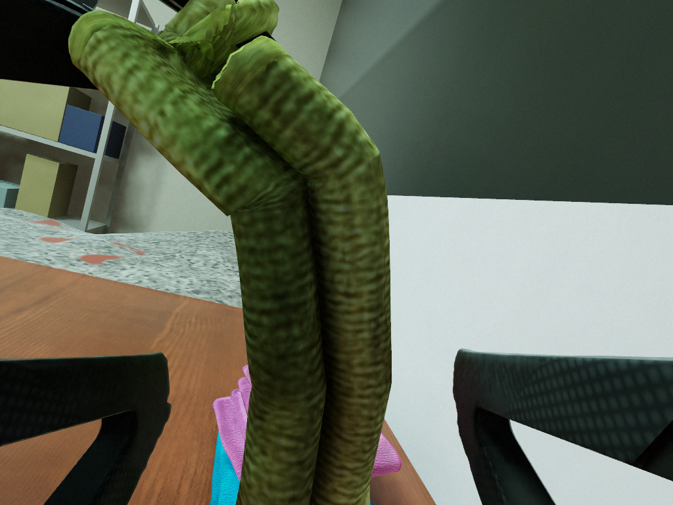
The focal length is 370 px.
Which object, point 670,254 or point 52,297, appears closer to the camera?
point 670,254

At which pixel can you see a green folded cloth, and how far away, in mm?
(319, 355), 64 mm

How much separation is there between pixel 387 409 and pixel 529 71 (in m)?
0.494

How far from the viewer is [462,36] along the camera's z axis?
65.6 centimetres

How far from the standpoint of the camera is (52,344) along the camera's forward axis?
48.4 cm

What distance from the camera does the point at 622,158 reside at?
0.311 meters

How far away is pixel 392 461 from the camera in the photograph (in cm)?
34.1

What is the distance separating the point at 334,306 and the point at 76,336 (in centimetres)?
59.4

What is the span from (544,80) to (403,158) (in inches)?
13.87

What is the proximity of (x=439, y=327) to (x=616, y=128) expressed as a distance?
284 mm

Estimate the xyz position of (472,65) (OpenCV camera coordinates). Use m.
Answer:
(0.217, -0.298, 0.594)

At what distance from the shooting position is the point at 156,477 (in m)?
0.329

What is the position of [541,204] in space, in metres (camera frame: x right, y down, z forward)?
(0.207, -0.049, 0.375)

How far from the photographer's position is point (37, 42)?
0.068m

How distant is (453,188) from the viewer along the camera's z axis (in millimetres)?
551

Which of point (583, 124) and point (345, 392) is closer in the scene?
point (345, 392)

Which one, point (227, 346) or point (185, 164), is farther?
point (227, 346)

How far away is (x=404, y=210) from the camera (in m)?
0.683
